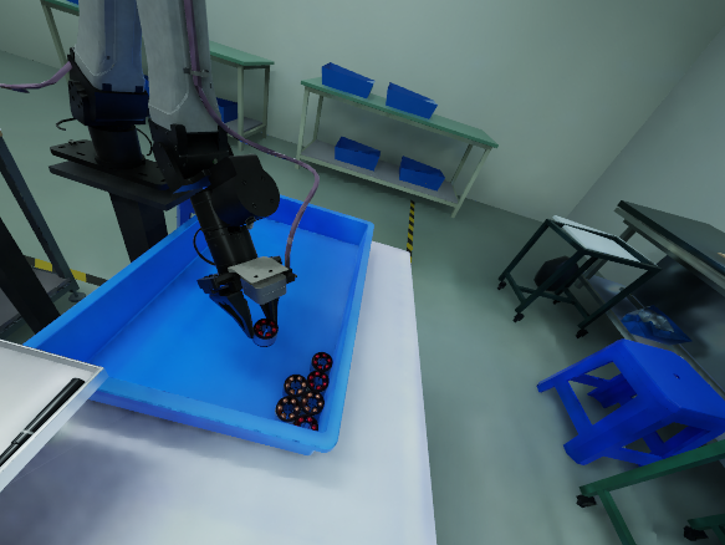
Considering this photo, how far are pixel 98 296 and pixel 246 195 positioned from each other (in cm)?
27.5

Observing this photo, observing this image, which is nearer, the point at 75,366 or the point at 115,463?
the point at 75,366

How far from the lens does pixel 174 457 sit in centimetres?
32.8

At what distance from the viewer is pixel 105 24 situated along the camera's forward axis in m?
0.314

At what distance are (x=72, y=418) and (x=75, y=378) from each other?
161 mm

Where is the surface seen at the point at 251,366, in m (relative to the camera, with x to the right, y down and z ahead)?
(-0.178, 0.150, 0.438)

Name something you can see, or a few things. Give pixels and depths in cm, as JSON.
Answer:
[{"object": "black rimmed cylinder", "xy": [259, 326], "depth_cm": 39.8}, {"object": "stool", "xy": [658, 400], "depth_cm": 102.9}, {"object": "black rod", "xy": [44, 413], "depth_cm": 21.2}]

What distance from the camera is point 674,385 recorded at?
107.9cm

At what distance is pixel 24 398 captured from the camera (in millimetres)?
225

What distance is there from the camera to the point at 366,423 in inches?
16.74

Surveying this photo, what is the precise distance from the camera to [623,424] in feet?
3.622

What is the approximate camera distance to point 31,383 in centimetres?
23.4

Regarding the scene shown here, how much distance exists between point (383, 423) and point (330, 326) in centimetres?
19.5

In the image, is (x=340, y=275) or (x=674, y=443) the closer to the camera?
(x=340, y=275)

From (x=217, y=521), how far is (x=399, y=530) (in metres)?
0.213

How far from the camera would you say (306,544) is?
30.5 centimetres

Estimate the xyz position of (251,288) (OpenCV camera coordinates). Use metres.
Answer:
(-0.129, 0.018, 0.316)
